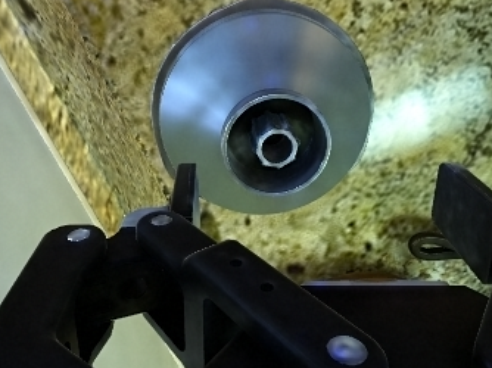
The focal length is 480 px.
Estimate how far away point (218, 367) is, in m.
0.08
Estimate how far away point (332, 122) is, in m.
0.26
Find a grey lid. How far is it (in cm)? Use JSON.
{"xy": [236, 102], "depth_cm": 24.5}
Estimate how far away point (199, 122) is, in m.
0.26
